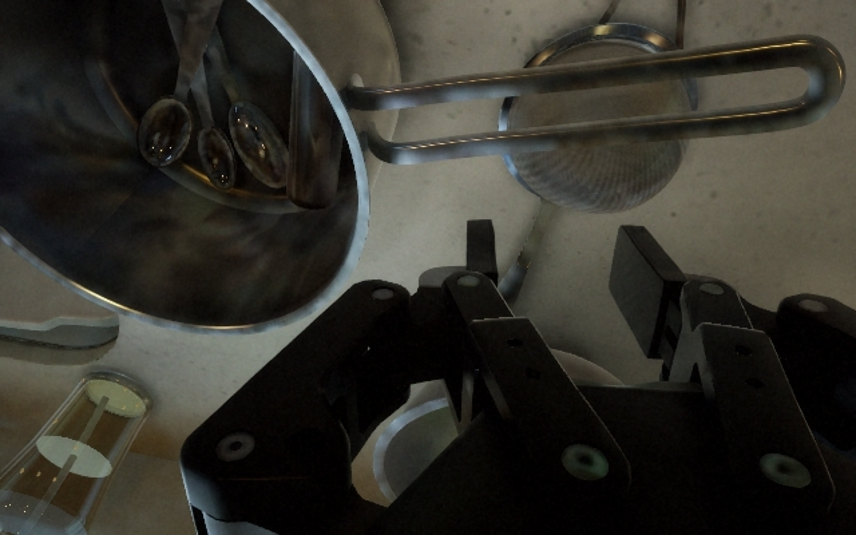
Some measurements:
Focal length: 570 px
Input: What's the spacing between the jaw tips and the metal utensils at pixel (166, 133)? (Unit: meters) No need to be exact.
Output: 0.23m.
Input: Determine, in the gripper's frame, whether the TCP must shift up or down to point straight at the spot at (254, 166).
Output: Down.
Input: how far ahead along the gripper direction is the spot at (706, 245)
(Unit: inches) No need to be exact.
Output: 6in.
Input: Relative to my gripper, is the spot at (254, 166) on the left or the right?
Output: Left.
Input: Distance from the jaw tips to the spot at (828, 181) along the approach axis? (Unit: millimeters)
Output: 126mm.
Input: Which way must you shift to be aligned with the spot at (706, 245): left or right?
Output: Right.
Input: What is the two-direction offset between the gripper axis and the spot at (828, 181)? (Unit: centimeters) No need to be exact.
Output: Right by 16cm / down by 2cm.
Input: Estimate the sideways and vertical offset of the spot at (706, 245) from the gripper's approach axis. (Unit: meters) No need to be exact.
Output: Right by 0.11m / down by 0.06m.
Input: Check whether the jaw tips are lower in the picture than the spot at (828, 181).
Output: Yes.
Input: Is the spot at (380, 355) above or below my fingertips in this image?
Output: Below.
